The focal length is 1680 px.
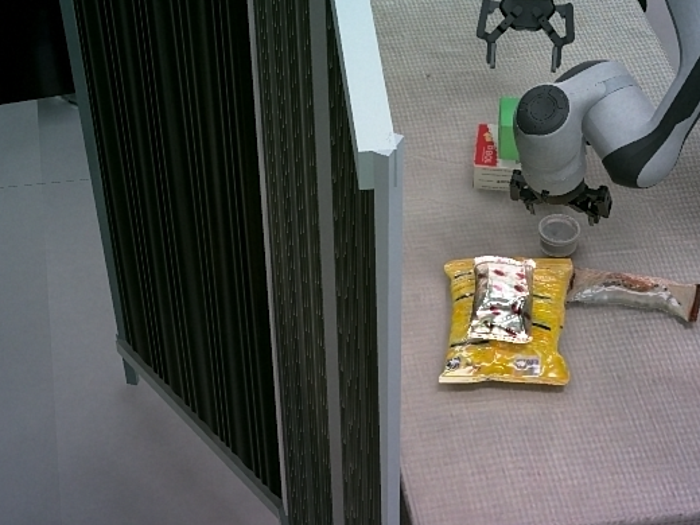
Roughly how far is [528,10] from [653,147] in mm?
481

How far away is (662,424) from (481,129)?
60.3 cm

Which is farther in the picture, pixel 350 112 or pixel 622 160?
pixel 622 160

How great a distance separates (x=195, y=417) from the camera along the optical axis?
10.015 feet

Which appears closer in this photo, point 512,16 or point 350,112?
point 350,112

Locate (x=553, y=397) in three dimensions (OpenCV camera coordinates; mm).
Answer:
(279, 185, 2299)

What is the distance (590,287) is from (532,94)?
1.238 feet

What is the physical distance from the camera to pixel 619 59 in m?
2.833

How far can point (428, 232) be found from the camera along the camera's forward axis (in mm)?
2538

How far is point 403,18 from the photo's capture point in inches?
115.23

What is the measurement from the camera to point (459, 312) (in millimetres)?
2365

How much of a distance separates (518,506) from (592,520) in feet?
0.314

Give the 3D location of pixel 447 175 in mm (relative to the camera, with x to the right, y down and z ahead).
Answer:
(153, -136, 2630)

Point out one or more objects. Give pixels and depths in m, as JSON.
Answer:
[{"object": "silver snack bag", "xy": [512, 322], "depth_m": 2.303}]

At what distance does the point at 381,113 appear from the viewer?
3.529 feet

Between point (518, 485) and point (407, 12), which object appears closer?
point (518, 485)

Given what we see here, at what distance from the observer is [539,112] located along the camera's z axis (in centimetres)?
214.0

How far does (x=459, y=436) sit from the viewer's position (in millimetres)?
2252
